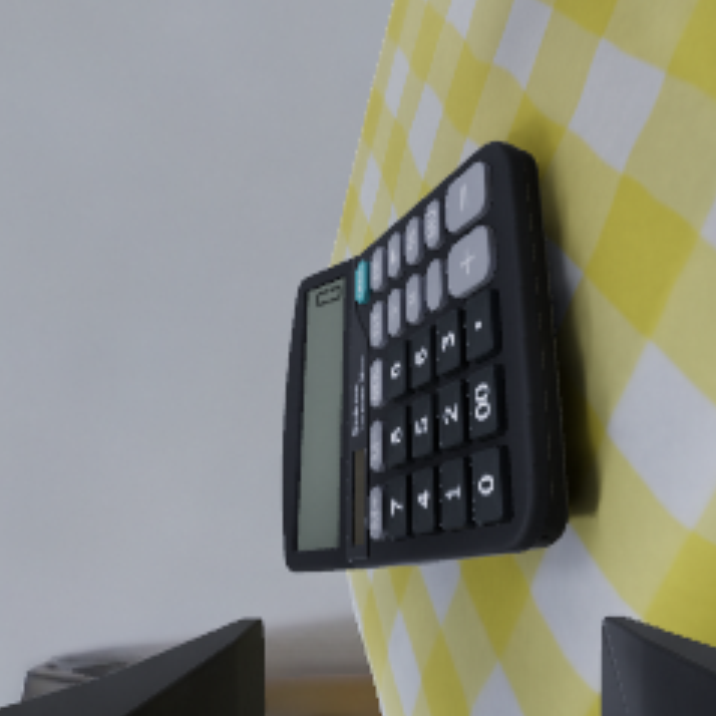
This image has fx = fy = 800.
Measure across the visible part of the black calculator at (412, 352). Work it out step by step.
Actual size ≈ 11.8 cm
Endpoints: (402, 216), (429, 565)
Size in pixels = √((429 − 402)² + (565 − 216)²) = 350 px
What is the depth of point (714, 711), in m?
0.065
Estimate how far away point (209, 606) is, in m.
1.089
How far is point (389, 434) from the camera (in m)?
0.260
